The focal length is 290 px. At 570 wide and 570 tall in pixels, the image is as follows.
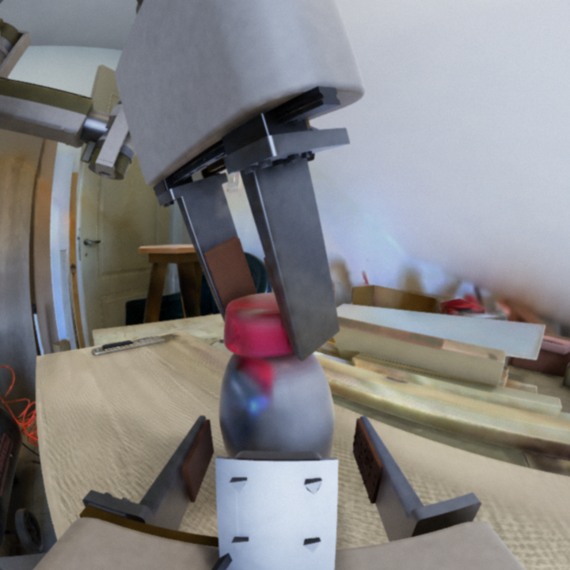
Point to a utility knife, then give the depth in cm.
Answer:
(124, 345), 38.8 cm

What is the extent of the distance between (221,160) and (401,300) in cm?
57.0

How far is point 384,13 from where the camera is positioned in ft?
1.642

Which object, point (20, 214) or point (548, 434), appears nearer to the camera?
point (548, 434)

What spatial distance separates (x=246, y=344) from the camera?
0.422 feet

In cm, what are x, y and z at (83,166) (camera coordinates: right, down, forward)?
(-106.8, -63.2, 118.0)

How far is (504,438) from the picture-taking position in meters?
0.192

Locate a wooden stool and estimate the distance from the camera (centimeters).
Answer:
(176,255), 78.3 centimeters

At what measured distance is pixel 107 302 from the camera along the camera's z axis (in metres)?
1.462

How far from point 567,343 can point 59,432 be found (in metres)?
0.663

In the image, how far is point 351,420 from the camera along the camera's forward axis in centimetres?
24.7

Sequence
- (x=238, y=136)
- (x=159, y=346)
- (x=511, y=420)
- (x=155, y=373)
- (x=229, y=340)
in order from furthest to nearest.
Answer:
(x=159, y=346) → (x=155, y=373) → (x=511, y=420) → (x=229, y=340) → (x=238, y=136)

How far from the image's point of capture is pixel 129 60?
10.2cm

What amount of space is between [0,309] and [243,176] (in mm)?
1897

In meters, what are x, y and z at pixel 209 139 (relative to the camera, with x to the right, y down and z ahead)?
(-0.026, -0.050, 0.088)

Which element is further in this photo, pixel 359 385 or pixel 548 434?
pixel 359 385

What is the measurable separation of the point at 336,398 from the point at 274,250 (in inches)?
10.68

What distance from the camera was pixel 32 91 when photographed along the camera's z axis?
9.65 inches

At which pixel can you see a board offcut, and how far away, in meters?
[454, 359], 0.275 meters

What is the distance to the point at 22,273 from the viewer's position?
1185 mm
